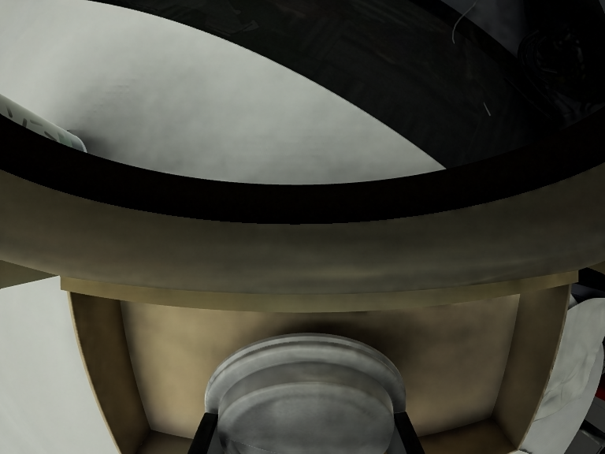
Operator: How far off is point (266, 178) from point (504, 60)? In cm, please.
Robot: Straight line: 129.7 cm.
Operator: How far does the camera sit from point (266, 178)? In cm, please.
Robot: Approximately 13.2 cm.
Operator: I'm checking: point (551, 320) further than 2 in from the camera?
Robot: Yes.
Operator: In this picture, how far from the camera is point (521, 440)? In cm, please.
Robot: Point (521, 440) sits about 9.6 cm away.
